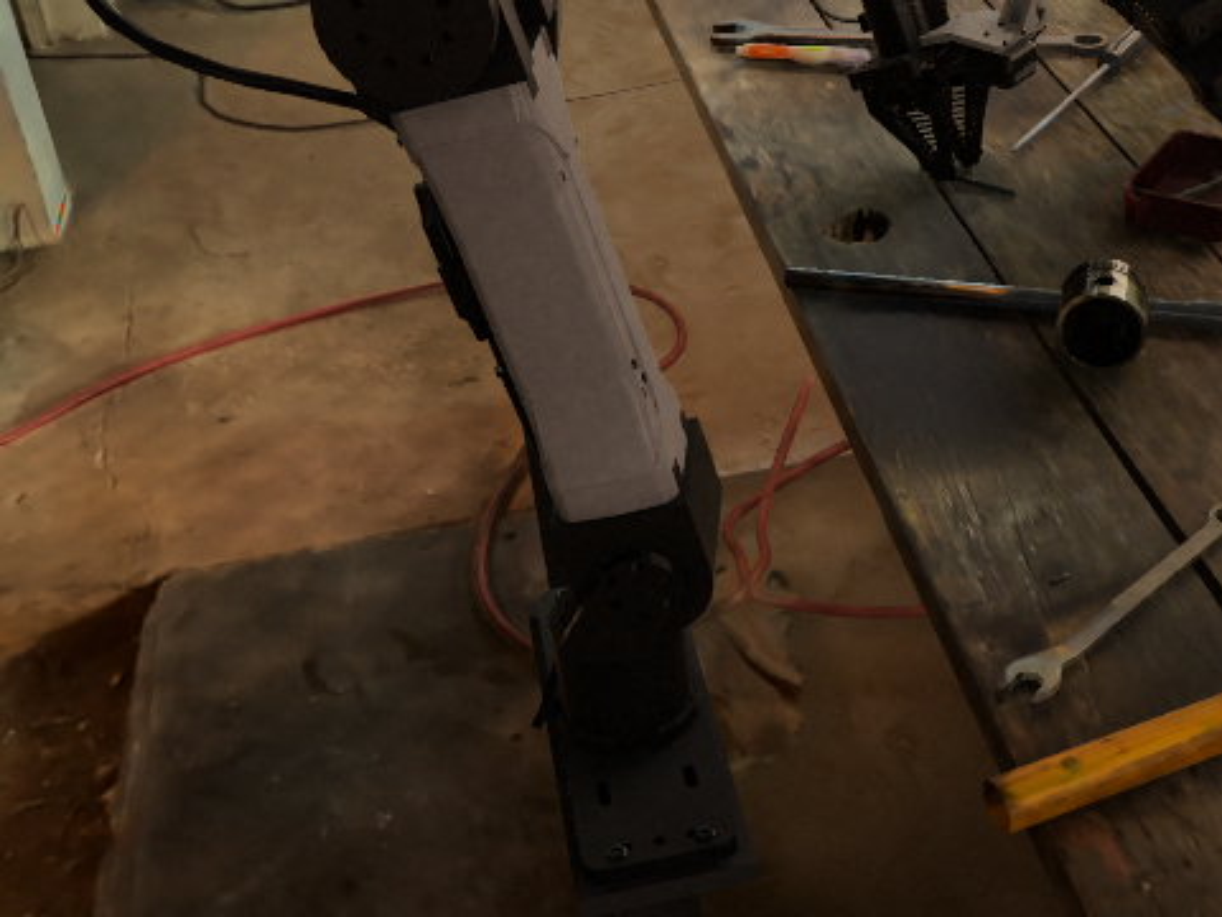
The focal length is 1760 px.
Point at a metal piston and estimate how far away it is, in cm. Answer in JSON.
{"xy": [1090, 319], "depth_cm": 112.2}
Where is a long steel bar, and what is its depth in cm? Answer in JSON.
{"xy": [798, 281], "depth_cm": 118.8}
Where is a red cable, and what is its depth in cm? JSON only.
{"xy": [759, 571], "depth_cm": 223.2}
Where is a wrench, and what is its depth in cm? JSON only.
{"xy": [1121, 610], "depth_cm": 90.1}
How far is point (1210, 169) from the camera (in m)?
1.312
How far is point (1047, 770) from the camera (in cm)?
78.2
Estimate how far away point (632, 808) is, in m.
0.794
